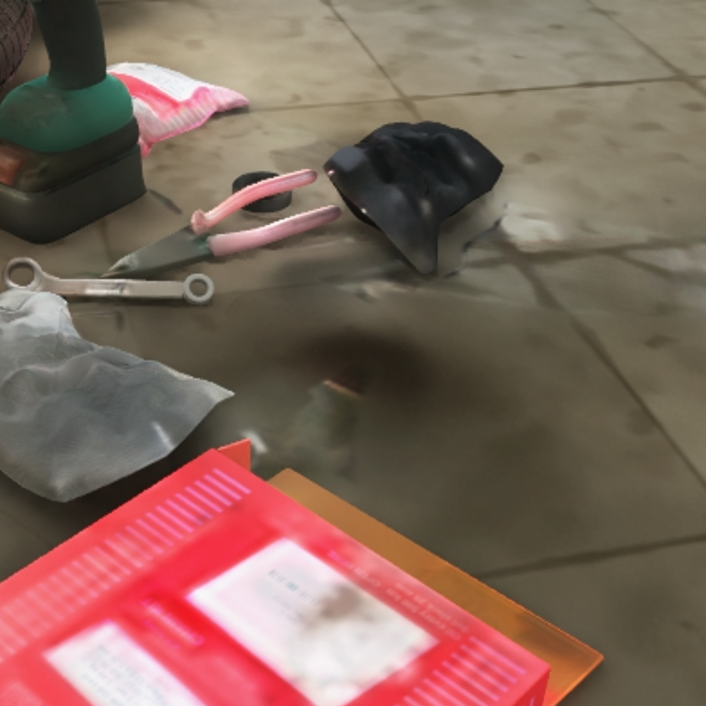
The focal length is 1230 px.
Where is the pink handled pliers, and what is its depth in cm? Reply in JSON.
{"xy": [177, 244], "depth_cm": 83.9}
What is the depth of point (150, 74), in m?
1.06
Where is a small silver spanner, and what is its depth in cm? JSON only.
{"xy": [162, 289], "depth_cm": 79.6}
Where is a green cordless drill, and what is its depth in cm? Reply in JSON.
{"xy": [76, 112], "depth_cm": 83.3}
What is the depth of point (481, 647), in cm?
51.2
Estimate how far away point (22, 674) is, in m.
0.49
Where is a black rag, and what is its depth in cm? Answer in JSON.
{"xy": [406, 179], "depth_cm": 88.0}
